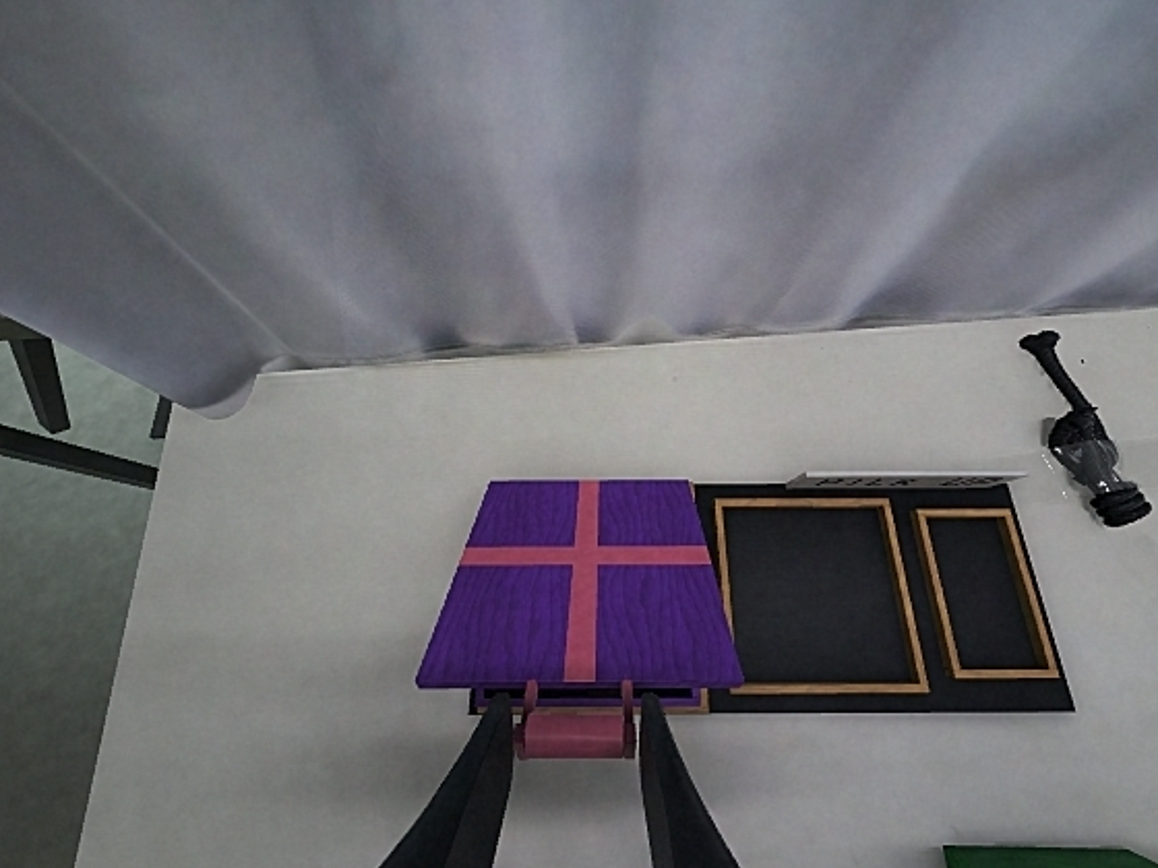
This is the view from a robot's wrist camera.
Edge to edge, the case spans 0.103 m.
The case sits 0.142 m from the camera.
